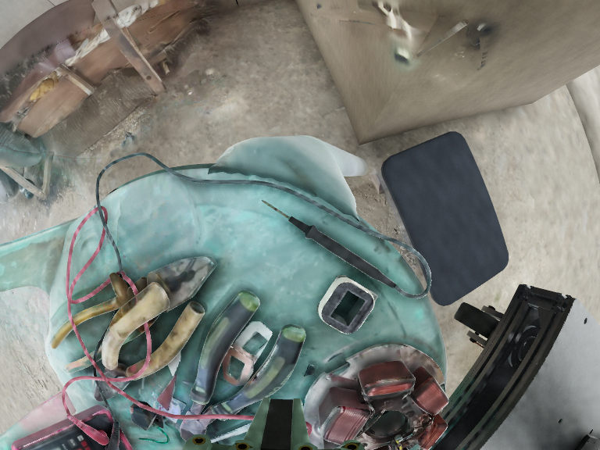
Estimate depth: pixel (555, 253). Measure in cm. 61.5
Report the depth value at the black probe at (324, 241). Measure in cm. 18.3
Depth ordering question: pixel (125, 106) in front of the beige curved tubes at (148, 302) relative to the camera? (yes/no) no
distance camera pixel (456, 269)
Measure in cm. 53.5
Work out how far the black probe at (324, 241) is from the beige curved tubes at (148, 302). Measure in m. 0.129
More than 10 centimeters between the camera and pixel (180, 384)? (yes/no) yes
